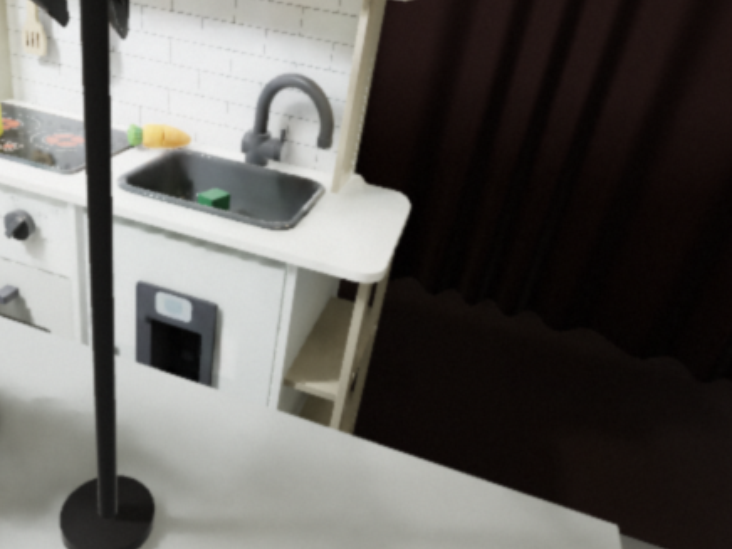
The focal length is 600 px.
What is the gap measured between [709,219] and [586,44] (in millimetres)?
489

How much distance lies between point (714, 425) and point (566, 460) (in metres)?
0.436

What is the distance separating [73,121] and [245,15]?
0.321 meters

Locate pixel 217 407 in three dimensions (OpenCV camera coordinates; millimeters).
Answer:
(-148, 131, 587)

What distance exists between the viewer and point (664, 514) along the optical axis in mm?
1196

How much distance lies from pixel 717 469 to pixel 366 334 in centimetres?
91.0

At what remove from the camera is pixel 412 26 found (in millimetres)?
1482

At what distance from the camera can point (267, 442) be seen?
0.562 meters

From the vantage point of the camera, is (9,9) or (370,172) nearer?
(9,9)

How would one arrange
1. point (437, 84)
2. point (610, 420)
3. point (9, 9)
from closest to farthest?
point (9, 9) < point (610, 420) < point (437, 84)

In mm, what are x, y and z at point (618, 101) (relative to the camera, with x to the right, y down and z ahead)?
(582, -405, 1468)

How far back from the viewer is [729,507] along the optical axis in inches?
49.12

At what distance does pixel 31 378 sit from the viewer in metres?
0.565

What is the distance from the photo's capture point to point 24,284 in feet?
2.521

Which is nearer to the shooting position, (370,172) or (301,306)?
(301,306)

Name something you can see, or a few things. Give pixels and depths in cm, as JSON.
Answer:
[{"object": "wooden slotted spatula", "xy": [29, 29], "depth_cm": 86.2}, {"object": "tap spout", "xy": [326, 111], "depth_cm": 77.5}, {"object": "sink basin", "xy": [259, 193], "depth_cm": 84.8}]

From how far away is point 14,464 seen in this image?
1.572ft

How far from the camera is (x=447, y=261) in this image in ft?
5.620
